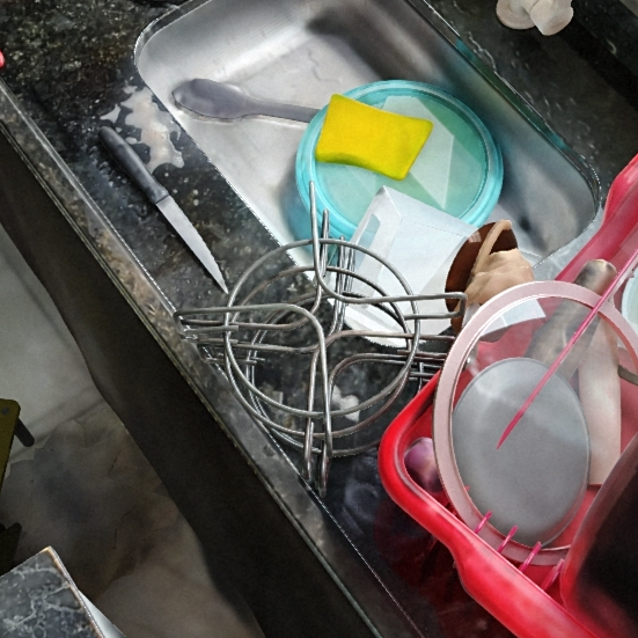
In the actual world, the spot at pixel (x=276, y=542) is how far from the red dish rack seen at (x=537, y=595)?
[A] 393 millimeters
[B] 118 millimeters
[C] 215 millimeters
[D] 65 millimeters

[A] 393 millimeters

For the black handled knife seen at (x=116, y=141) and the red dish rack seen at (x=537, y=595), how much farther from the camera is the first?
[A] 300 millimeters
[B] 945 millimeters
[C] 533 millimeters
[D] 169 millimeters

[A] 300 millimeters

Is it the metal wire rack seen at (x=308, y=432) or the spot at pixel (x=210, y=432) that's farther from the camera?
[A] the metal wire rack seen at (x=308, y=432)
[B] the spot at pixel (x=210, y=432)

[B] the spot at pixel (x=210, y=432)

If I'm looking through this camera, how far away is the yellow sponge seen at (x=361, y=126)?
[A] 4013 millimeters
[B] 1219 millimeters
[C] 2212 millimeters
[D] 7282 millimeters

[B] 1219 millimeters

